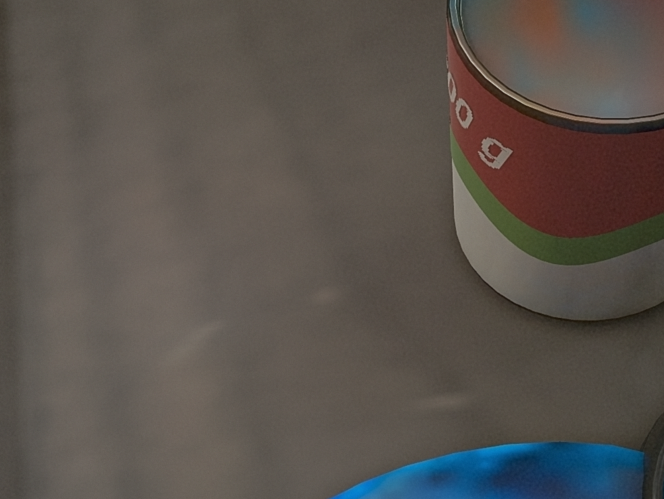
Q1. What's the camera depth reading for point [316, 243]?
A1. 0.409 meters.

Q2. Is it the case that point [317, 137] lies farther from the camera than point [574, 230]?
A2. Yes.

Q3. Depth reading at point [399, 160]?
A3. 0.418 meters.

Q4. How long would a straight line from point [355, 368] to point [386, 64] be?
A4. 0.093 meters.

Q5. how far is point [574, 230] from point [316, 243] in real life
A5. 0.088 meters.

